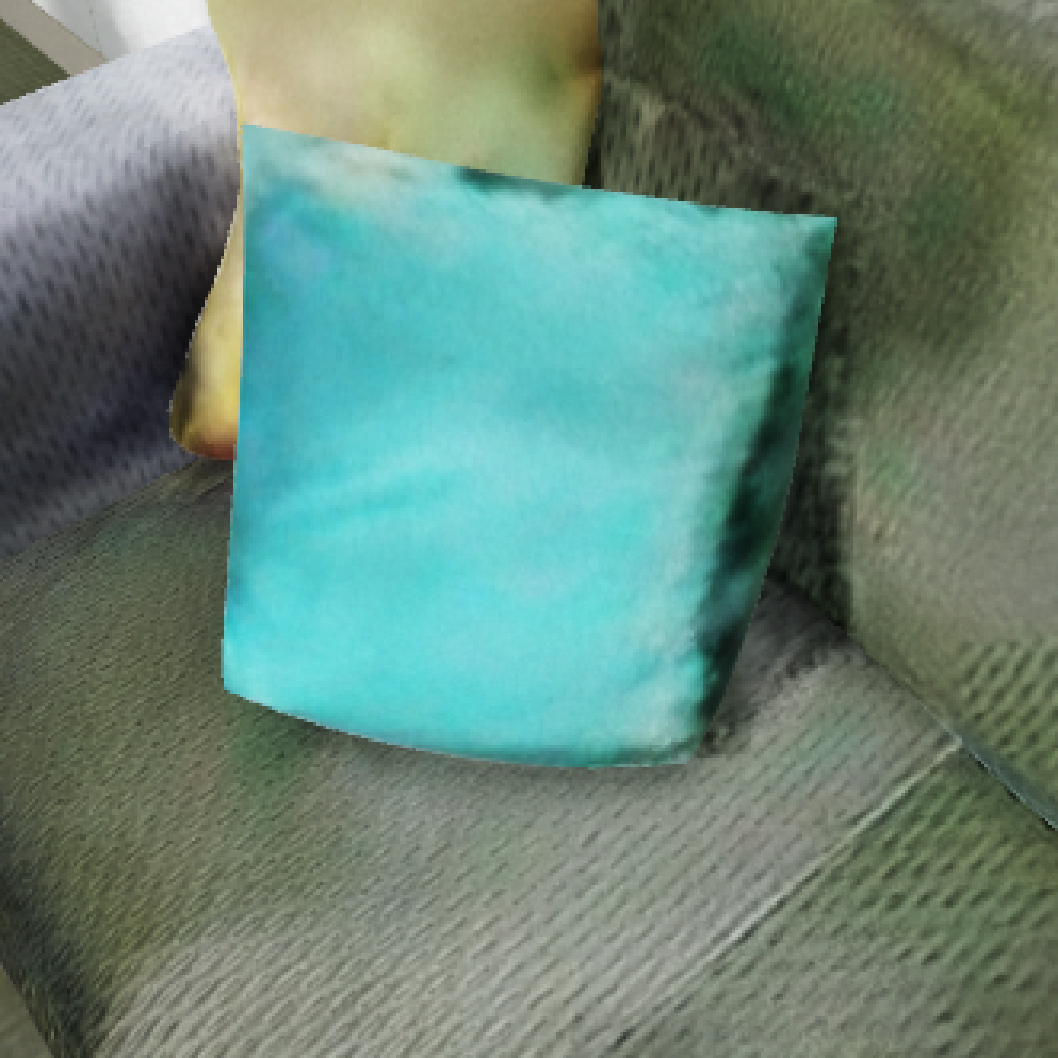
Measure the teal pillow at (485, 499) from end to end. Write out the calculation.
Actual size: about 29.3 cm
Edge pixels: (445, 754), (537, 179)
Size in pixels = sqrt((537 - 445)^2 + (754 - 179)^2) = 582 px
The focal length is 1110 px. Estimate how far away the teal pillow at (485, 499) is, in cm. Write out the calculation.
Distance = focal length * actual size / size in pixels = 1110 * 29.3 / 582 = 55.9 cm
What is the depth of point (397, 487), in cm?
54.0
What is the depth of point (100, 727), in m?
0.659
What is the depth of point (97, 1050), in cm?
57.5
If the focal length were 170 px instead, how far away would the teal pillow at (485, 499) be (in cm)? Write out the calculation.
Distance = focal length * actual size / size in pixels = 170 * 29.3 / 582 = 8.6 cm
